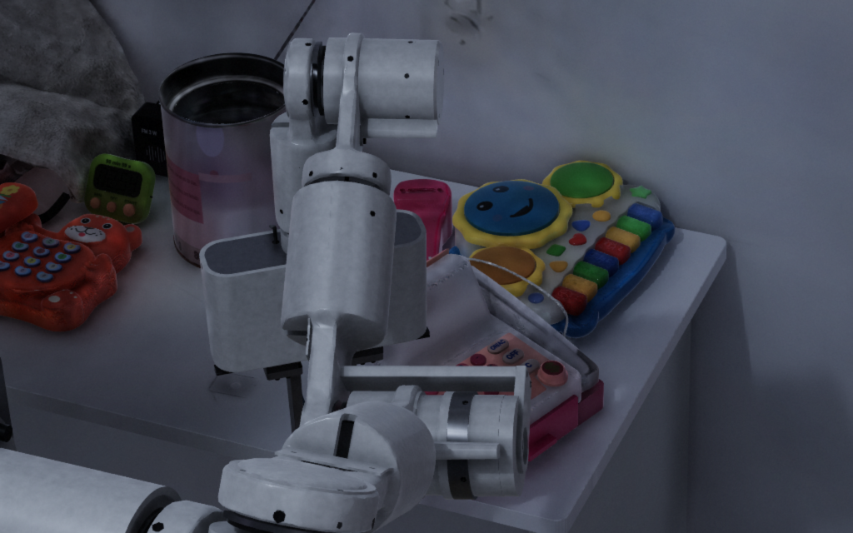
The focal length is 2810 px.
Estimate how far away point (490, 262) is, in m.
2.522
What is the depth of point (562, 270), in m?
2.538
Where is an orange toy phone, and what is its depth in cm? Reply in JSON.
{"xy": [66, 260], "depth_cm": 259.0}
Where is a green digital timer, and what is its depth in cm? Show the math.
Pixel: (135, 183)
Edge pixels: (87, 182), (152, 195)
Span in pixels = sqrt((152 - 87)**2 + (195 - 182)**2) = 66 px
True span ~ 6.7 cm
Distance from the camera = focal length * true span / span in pixels = 2810 * 6.7 / 66 = 285.3 cm
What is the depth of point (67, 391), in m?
2.494
